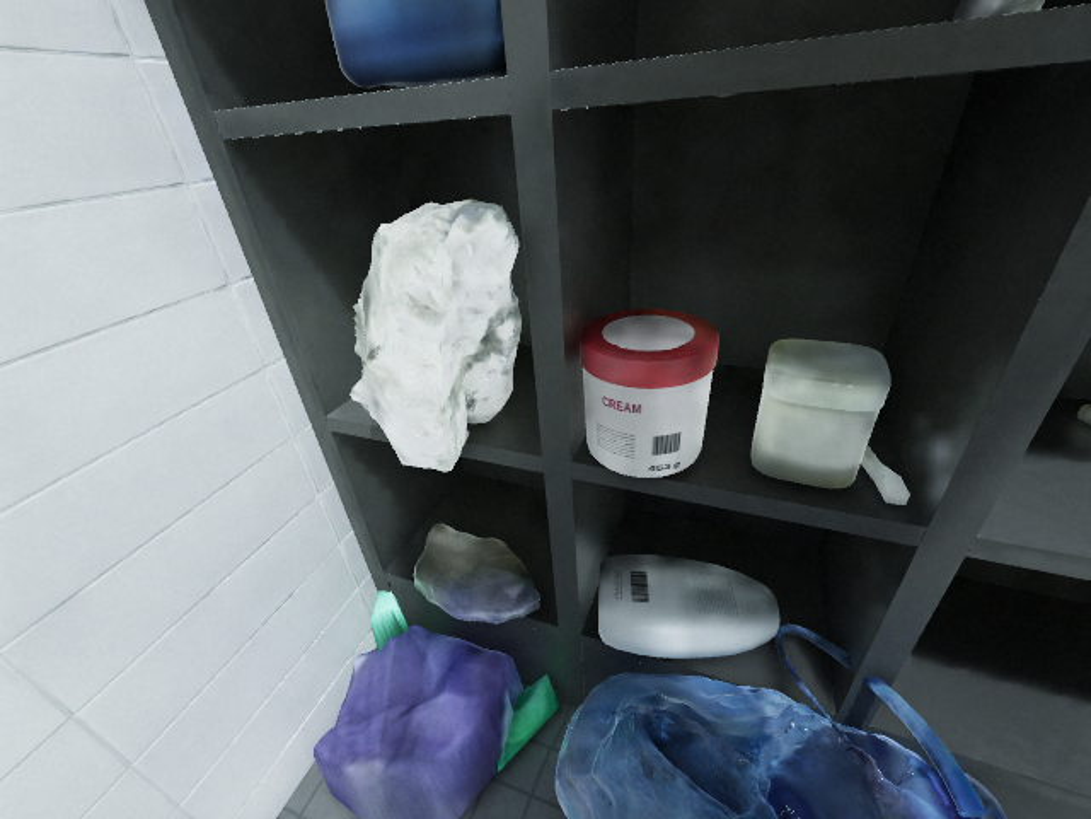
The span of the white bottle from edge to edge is 9.6 cm.
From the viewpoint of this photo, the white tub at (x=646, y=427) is 31.9 cm away.
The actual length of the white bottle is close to 17.0 cm.
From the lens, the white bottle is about 45.7 cm away.
